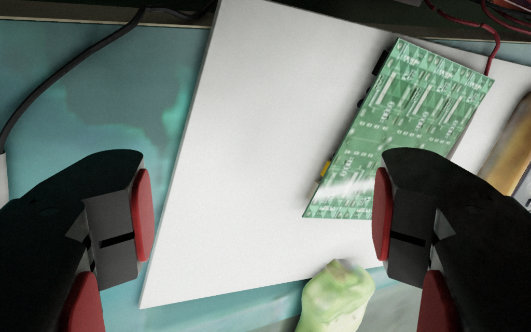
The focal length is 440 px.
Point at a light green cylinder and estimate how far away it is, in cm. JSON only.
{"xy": [345, 297], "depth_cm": 39.9}
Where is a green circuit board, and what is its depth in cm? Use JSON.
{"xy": [419, 102], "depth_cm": 33.1}
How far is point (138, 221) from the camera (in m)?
0.17
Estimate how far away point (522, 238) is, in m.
0.12
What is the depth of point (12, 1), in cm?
21.1
